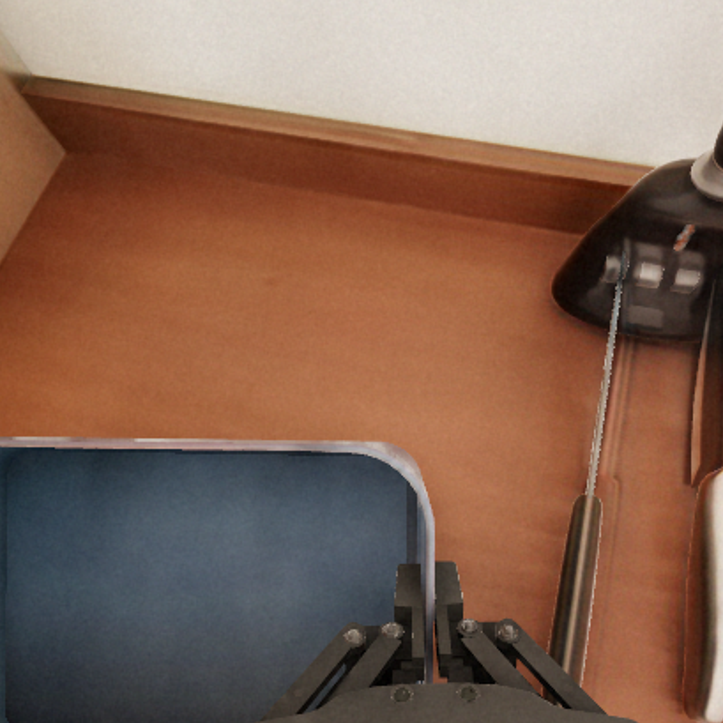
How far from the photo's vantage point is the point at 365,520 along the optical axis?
0.26 metres

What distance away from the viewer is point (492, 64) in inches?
12.11

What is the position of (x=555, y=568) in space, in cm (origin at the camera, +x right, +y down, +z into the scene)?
(10.9, 11.6, 28.1)

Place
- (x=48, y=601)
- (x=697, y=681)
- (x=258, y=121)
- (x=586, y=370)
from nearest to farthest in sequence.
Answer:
(x=697, y=681) < (x=48, y=601) < (x=586, y=370) < (x=258, y=121)

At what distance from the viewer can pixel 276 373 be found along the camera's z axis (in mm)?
356

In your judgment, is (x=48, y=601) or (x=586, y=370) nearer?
(x=48, y=601)

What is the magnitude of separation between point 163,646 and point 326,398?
15.9 cm

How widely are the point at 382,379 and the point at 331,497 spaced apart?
0.11 metres

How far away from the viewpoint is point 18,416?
1.200 ft

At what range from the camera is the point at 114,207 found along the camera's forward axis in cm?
43.4

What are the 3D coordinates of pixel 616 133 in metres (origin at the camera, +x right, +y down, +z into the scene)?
(0.153, -0.134, 0.318)

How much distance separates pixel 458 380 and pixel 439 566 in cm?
18.7

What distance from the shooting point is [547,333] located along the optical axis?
1.131ft

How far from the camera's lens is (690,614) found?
0.788 feet

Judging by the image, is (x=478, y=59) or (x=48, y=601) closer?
(x=48, y=601)

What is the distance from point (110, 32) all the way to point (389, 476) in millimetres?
330

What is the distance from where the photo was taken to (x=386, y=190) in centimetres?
39.3
